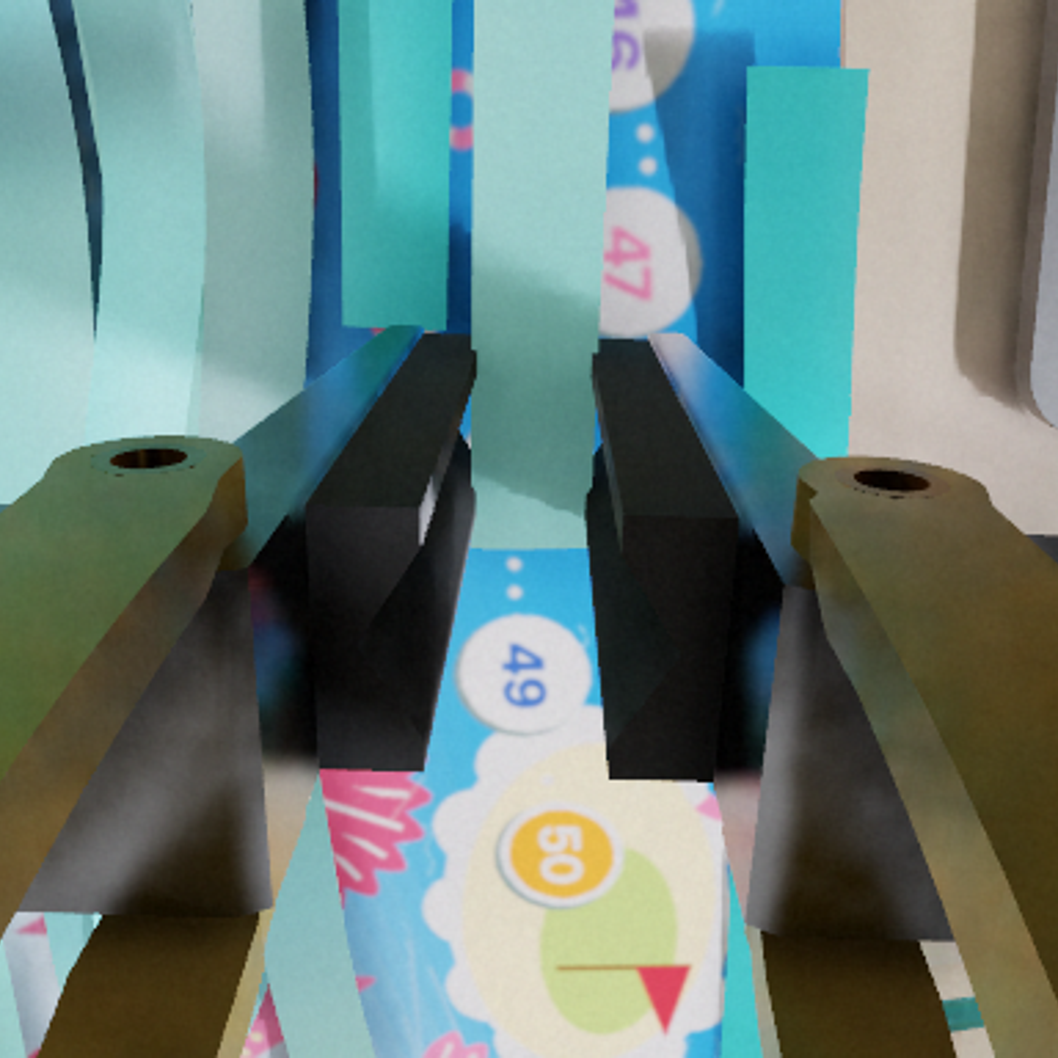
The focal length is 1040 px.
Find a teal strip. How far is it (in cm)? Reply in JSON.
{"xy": [381, 50], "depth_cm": 14.1}
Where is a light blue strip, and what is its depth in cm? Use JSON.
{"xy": [541, 332], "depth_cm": 11.9}
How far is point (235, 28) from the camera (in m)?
0.140
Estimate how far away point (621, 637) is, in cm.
8.4
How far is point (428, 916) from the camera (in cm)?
18.5
